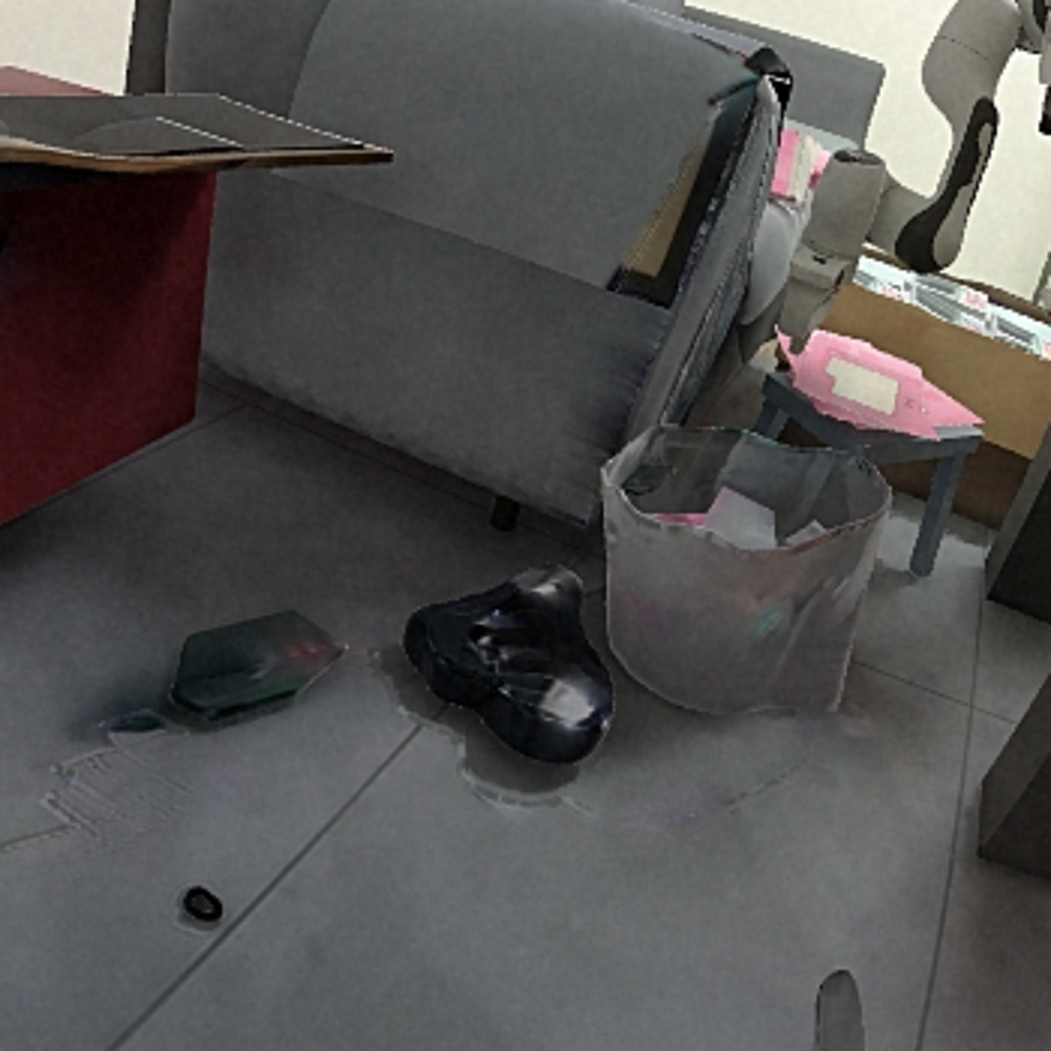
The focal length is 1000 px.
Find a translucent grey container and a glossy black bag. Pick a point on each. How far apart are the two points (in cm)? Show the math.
Translucent grey container: at (785, 581), depth ≈ 105.4 cm
Glossy black bag: at (536, 659), depth ≈ 107.6 cm
Gap in the image plane ≈ 28.6 cm
Depth gap = 107.6 − 105.4 = 2.2 cm
Distance = √(gap in the image plane² + depth gap²) = √(28.6² + 2.2²) = 28.7 cm
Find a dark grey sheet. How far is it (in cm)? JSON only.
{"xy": [58, 127], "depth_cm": 85.4}
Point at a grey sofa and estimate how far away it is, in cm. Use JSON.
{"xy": [638, 154], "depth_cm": 100.6}
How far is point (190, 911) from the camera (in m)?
0.748
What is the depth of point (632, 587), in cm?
113.0
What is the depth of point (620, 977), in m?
0.791
